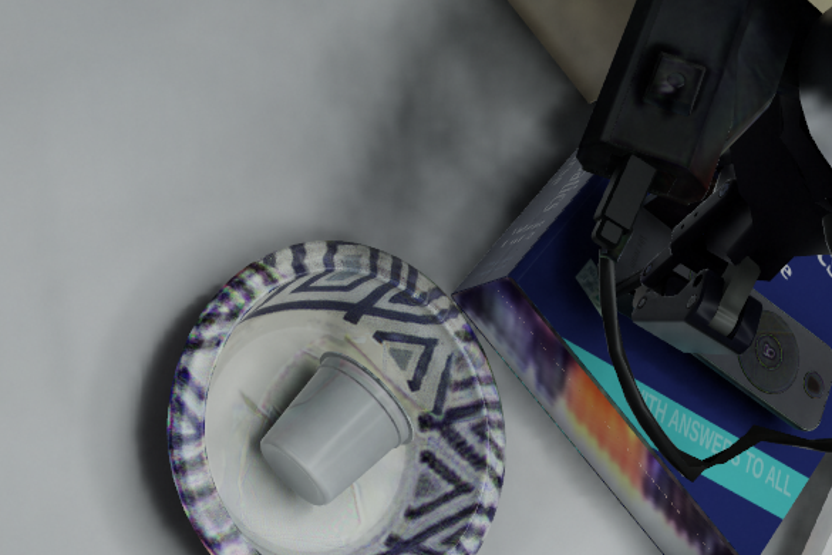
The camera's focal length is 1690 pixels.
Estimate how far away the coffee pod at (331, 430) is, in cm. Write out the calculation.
Actual size ≈ 4.1 cm
Endpoints: (297, 396), (369, 468)
Size in pixels = √((369 − 297)² + (468 − 396)²) = 102 px
Depth = focal length × actual size / size in pixels = 1690 × 4.1 / 102 = 67.9 cm
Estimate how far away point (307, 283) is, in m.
0.688
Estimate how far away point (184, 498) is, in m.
0.628
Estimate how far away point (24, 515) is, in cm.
62.7
